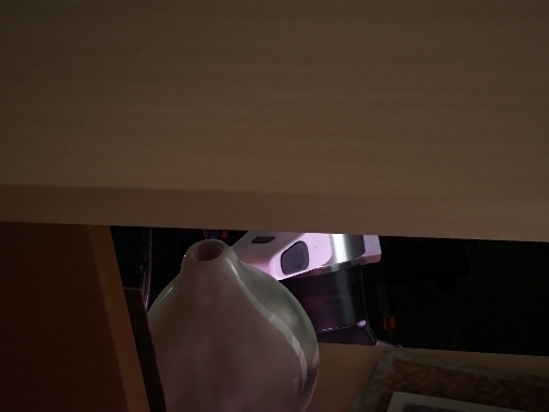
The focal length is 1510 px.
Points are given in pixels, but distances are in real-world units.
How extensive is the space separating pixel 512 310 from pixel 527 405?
7.047ft

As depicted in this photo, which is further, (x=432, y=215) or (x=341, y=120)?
(x=341, y=120)

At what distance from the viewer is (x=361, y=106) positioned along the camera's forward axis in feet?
1.901

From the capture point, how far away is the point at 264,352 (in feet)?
2.576

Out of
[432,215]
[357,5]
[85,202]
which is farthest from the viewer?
[357,5]

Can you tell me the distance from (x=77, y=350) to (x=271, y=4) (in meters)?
0.174

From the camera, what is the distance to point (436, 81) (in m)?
0.589

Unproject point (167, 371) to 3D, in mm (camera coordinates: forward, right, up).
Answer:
(791, -56, -87)

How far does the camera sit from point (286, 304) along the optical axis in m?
0.806

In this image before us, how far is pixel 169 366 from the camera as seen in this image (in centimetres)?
79.0

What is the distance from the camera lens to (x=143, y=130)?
586 mm

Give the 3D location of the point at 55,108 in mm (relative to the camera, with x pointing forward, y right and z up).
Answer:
(611, -88, 39)

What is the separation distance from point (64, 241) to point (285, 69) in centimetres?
11.3

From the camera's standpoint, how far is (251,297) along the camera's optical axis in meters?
0.791

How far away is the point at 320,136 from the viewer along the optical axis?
1.853ft

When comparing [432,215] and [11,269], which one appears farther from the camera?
[11,269]

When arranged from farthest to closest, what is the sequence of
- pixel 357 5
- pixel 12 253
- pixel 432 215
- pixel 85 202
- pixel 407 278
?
1. pixel 407 278
2. pixel 357 5
3. pixel 12 253
4. pixel 85 202
5. pixel 432 215

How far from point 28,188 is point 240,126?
0.084m

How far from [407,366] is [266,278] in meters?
0.106

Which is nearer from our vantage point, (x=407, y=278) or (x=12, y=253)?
(x=12, y=253)

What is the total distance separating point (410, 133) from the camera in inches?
21.97

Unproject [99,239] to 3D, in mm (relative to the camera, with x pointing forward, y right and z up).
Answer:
(591, -68, -13)
